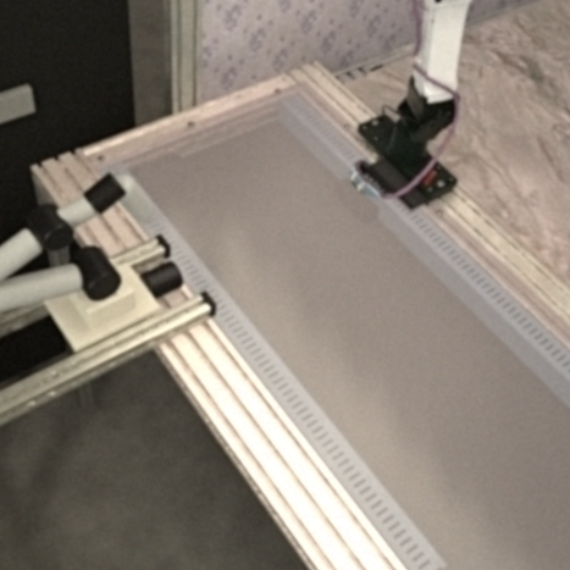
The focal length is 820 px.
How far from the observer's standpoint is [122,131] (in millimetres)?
1578

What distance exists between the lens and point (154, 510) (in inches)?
71.65

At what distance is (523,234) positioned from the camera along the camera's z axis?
1356 millimetres

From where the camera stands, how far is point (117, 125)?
5.116 ft

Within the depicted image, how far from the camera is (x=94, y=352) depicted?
3.636ft

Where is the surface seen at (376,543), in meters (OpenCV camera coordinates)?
(0.111, 0.313, 1.015)

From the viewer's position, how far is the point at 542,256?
4.361 ft

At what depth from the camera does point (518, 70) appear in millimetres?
1640

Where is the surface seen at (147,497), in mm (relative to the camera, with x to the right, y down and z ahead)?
(-306, 468, 1837)

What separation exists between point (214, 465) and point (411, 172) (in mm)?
875

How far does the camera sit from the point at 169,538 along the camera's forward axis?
5.856 feet

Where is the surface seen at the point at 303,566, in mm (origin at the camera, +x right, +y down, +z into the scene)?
(38, 597, 1775)

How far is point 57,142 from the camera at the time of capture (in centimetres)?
150.2
